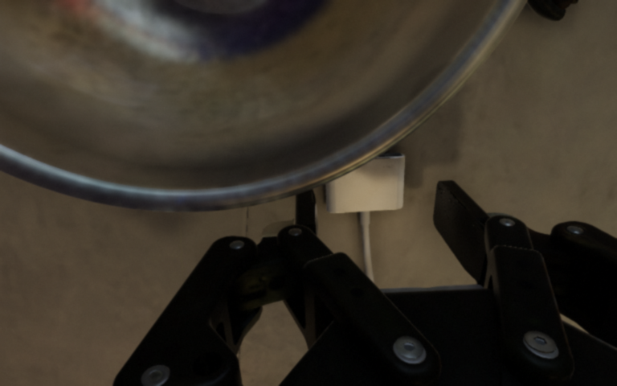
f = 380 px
How much distance separates the camera from the spot at [123, 273]?
Answer: Approx. 0.196 metres
Quick one: depth of the spot at [541, 149]?
Answer: Approx. 0.187 metres
Which object, the spot at [127, 132] or the spot at [561, 22], has more distance to the camera?
Answer: The spot at [561, 22]
How much distance lies between the spot at [203, 0] and the spot at [561, 22], point to point?
Answer: Approx. 0.156 metres
The spot at [203, 0] or the spot at [37, 114], which one's closer?
Answer: The spot at [37, 114]
What is the distance between the camera and the spot at [588, 21]?
Answer: Approx. 0.168 metres
